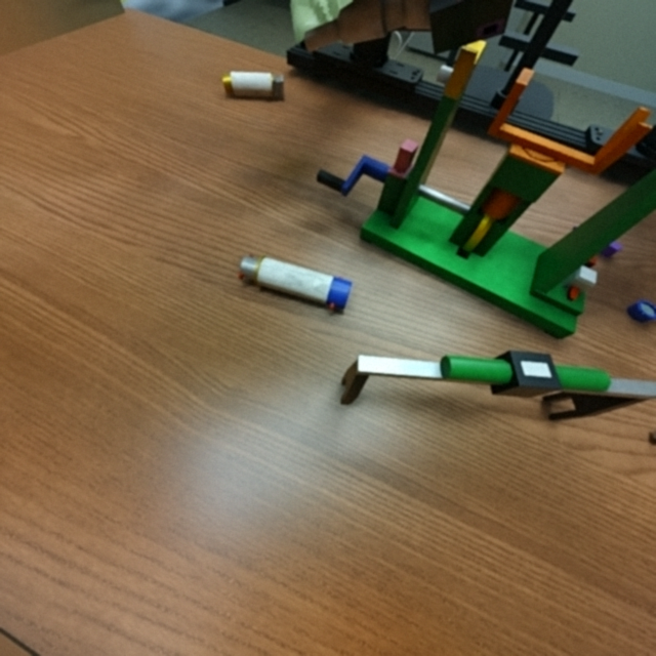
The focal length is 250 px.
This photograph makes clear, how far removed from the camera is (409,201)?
27.6 centimetres

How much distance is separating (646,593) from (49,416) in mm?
471

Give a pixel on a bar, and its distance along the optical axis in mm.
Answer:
[505,367], 150 mm

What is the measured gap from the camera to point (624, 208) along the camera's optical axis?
0.674 feet

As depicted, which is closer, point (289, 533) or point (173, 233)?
point (289, 533)

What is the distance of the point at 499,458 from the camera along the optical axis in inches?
8.54

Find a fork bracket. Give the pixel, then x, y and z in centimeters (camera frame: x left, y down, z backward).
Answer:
(620, 144), at (-20.6, -13.0, -17.8)

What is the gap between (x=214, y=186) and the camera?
0.34 m

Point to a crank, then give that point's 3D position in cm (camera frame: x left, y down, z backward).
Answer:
(381, 171), at (-6.1, -17.8, -28.8)

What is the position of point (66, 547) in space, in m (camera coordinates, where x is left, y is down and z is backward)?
(0.174, 0.146, -0.168)

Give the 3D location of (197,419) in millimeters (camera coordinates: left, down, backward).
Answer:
(108, 76, -209)

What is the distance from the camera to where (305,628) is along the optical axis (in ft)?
0.53

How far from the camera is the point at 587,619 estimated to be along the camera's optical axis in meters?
0.17

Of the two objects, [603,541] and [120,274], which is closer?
[603,541]

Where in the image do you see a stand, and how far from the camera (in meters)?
(641,201), 0.193 meters

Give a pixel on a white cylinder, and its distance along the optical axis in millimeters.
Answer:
(248, 80), 427 millimeters

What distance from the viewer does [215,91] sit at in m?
0.45

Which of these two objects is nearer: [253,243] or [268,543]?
[268,543]

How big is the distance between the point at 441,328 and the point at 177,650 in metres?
0.31

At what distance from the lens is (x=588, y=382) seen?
152 mm

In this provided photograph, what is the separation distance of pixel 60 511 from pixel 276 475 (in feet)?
0.48

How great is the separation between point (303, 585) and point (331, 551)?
0.03m
